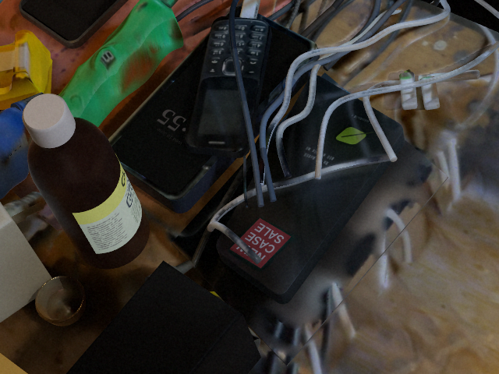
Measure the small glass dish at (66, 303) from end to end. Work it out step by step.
True span: about 3.6 cm
Edges: (60, 275), (60, 325)
Span in the image = 325 - 275 = 50 px
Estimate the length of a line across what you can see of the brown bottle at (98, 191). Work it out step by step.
True span: about 5.5 cm
Edges: (54, 215), (127, 176)
Span in the image = sqrt((127 - 54)^2 + (215 - 176)^2) = 83 px
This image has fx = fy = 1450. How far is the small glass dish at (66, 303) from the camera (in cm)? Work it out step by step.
Distance = focal length * true span / span in the image = 1450 * 3.6 / 50 = 104.4 cm
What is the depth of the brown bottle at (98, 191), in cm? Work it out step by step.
Distance = focal length * true span / span in the image = 1450 * 5.5 / 83 = 96.1 cm
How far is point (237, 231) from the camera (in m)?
1.001
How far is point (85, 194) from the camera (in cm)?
93.0
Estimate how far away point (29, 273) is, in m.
0.993
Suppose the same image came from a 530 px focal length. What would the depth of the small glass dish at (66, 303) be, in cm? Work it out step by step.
Distance = focal length * true span / span in the image = 530 * 3.6 / 50 = 38.2 cm
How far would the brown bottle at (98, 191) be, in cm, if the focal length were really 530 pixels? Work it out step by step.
Distance = focal length * true span / span in the image = 530 * 5.5 / 83 = 35.1 cm
